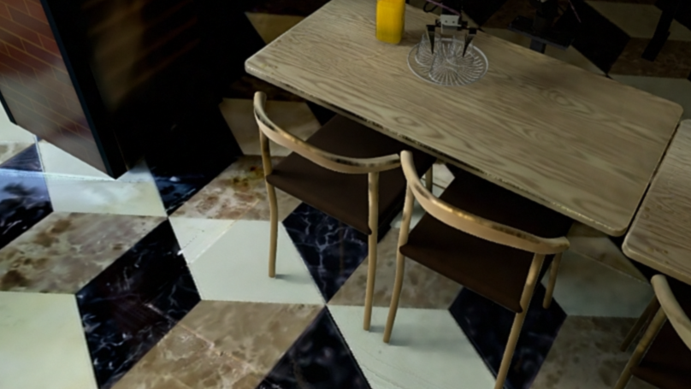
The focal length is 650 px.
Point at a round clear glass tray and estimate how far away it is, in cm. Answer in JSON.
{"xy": [463, 75], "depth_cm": 197.1}
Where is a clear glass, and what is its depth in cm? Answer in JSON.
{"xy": [444, 65], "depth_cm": 189.9}
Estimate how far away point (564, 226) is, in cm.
194.1
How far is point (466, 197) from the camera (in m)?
2.00
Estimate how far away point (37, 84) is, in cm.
241.5
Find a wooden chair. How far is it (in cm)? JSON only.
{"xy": [480, 232], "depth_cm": 155.6}
